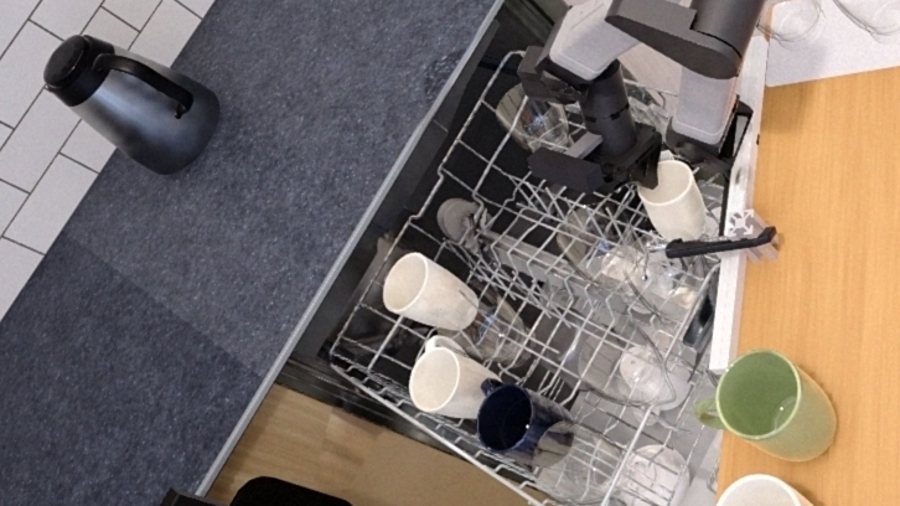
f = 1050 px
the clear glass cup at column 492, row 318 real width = 0.09 m
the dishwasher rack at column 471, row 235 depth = 1.56 m
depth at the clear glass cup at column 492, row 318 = 1.43 m
